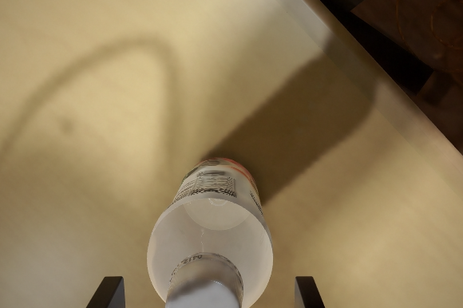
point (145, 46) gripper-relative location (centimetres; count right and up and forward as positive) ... -6.3, 11.1, 20.1
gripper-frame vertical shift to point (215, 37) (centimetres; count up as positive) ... 11.8
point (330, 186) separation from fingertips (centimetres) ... 21.5
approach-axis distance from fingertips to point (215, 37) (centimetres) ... 20.1
